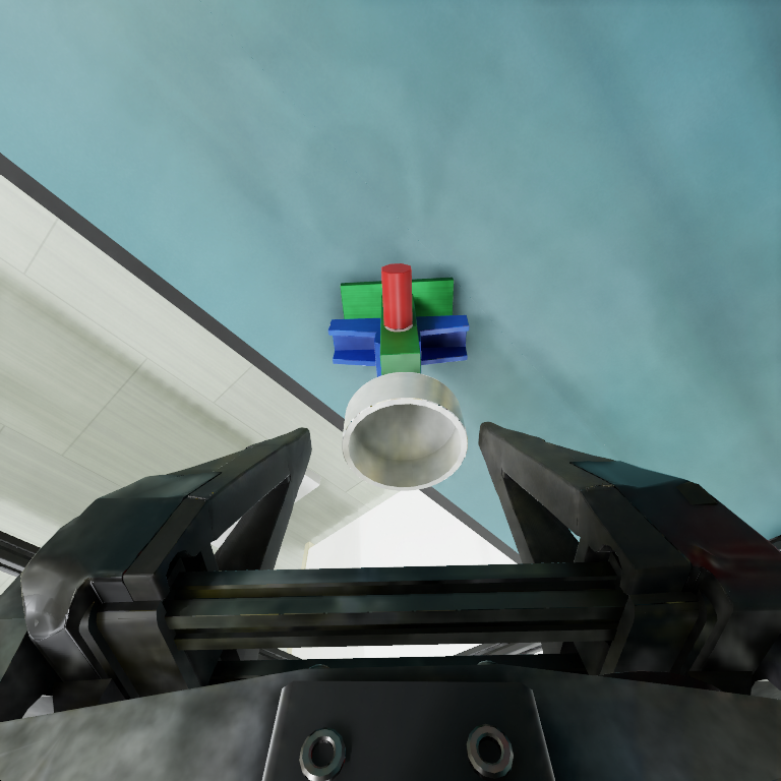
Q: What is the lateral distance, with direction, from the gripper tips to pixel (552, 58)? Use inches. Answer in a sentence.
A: Seen from the wrist camera, pixel (552, 58) is offset from the fingertips by 2.6 in right.
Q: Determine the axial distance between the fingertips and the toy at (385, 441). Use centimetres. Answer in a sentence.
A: Along the gripper's pointing direction, the toy at (385, 441) lies ahead of the fingertips by 1.7 cm.
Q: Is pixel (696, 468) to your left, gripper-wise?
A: nope
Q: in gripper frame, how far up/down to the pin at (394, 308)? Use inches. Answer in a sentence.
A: The up/down move of the end effector in its own frame that lines it up with the pin at (394, 308) is 1.4 in up.
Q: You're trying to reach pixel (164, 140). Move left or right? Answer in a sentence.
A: To center on pixel (164, 140), the arm must translate left.
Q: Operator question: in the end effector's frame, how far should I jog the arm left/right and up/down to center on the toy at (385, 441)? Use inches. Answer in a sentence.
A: To line the gripper up with the toy at (385, 441) in its own frame, it should move 0.1 in left and 0.4 in down.
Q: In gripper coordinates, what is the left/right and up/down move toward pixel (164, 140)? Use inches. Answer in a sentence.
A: To center pixel (164, 140) on the tool axis, the gripper moves 4.0 in left and 4.0 in up.
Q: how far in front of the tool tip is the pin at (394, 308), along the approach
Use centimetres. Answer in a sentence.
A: Counting only the direction the gripper points, the pin at (394, 308) is ahead of the jaw tips by 5.0 cm.
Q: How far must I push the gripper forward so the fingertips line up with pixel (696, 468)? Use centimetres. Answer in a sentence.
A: Projected onto the approach axis, the distance from the fingertips to pixel (696, 468) comes to 11.8 cm.
